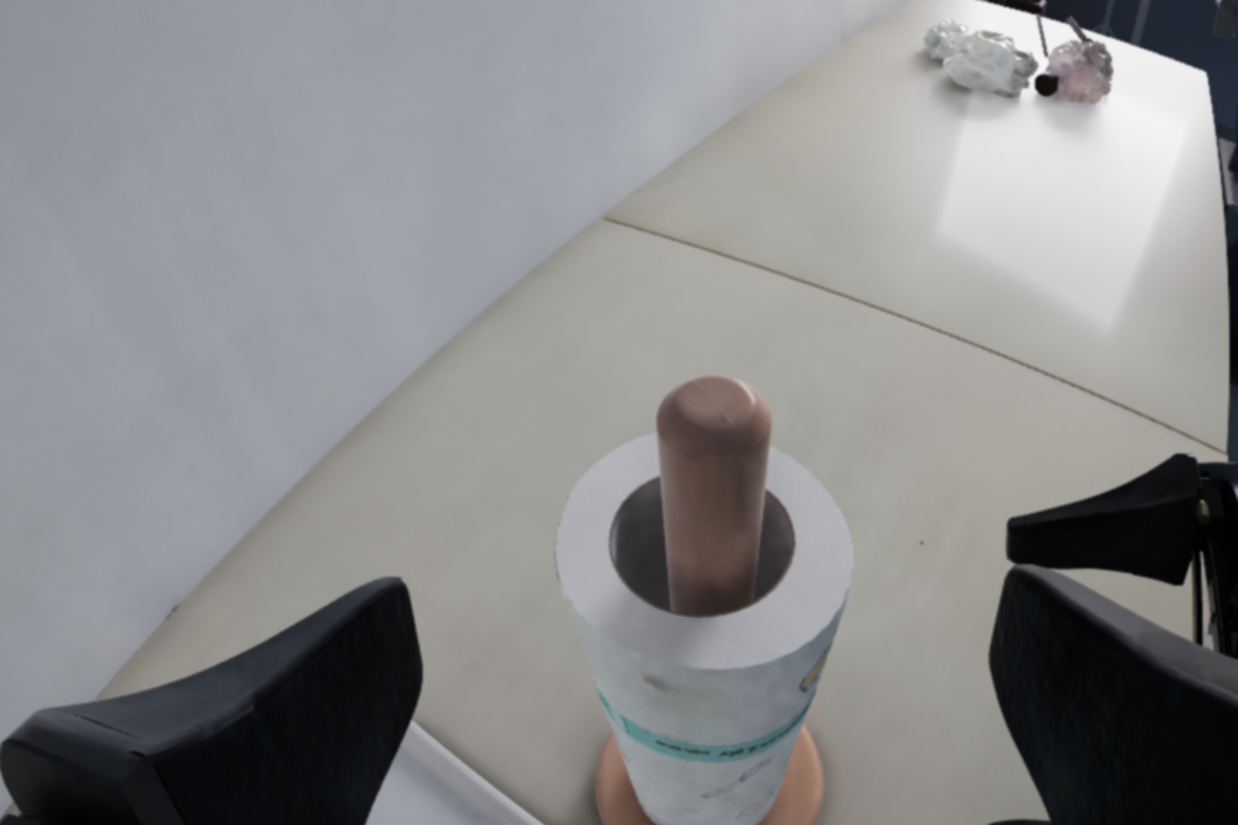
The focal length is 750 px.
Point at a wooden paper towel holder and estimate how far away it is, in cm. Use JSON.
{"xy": [705, 519], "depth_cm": 17.4}
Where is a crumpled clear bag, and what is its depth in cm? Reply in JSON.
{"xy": [972, 67], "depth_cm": 99.9}
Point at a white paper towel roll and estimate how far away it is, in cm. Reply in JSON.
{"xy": [699, 705], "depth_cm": 19.5}
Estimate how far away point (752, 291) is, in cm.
69.7
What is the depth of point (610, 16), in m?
0.648
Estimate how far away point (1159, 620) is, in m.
0.462
